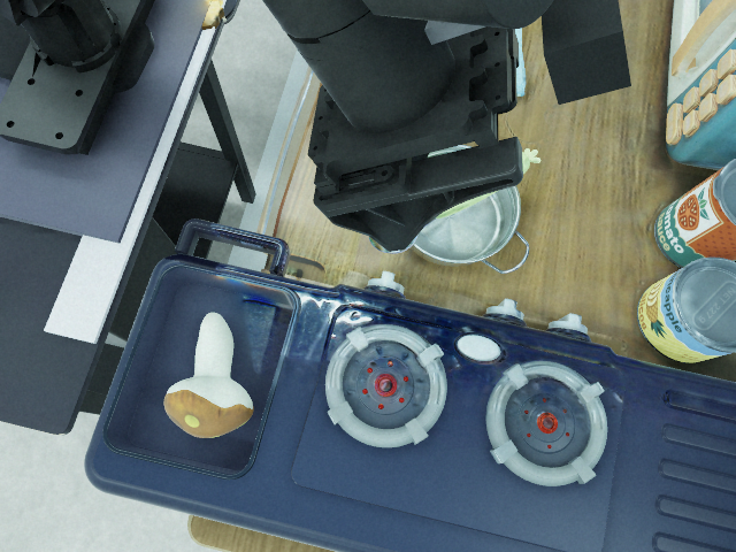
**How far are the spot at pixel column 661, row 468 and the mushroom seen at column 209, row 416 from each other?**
around 11.7 inches

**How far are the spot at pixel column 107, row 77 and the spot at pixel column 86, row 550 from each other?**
around 34.5 inches

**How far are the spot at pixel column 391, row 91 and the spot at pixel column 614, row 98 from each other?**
around 14.2 inches

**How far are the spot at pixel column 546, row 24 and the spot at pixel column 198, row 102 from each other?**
around 47.0 inches

